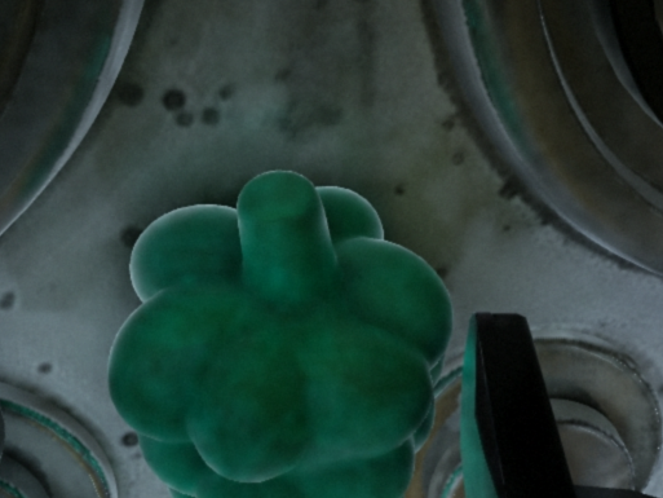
Q1. For this photo, is point (340, 446) or point (459, 313) closer to the camera?
A1. Point (340, 446)

Q2. For this photo, is point (586, 366) or the green grapes seen at (321, 400) closer to the camera?
A2. The green grapes seen at (321, 400)

Q3. For this photo, is point (441, 389) or point (389, 106) closer to the camera?
A3. Point (389, 106)

Q4. For this photo, is point (256, 258) or point (185, 83) closer to the camera?
A4. Point (256, 258)

Q5. What's the length of the vector from the green grapes seen at (321, 400) to point (185, 83), in centimetres? Roughly is fine.
A5. 5 cm

Q6. How far is point (256, 258) to point (441, 389), in centimetres? Roughly is fine.
A6. 6 cm

